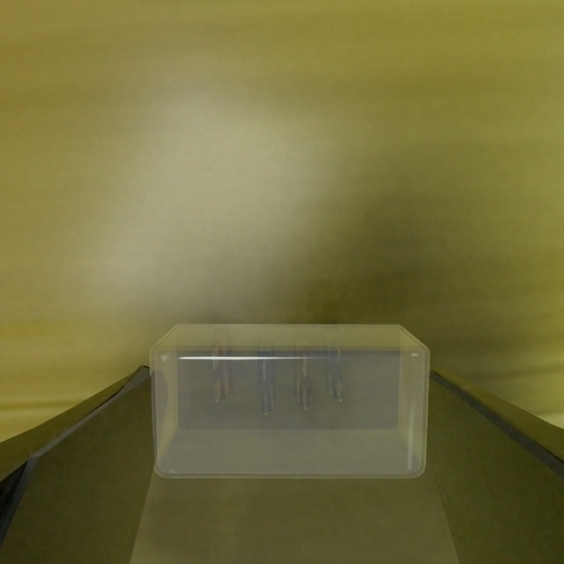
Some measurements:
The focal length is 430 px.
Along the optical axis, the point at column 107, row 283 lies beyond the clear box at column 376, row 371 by 3.5 cm.
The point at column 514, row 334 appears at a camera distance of 13.6 cm.
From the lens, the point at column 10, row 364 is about 13.5 cm away.
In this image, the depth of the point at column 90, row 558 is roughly 7.1 cm.
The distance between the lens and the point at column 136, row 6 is 12.4 cm.
